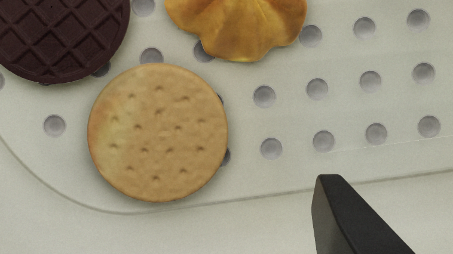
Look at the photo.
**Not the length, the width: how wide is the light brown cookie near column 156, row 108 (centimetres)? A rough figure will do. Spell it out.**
four centimetres

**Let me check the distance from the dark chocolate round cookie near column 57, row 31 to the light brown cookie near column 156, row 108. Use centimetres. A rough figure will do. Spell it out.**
four centimetres

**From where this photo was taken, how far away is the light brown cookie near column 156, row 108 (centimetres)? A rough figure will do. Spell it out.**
nineteen centimetres

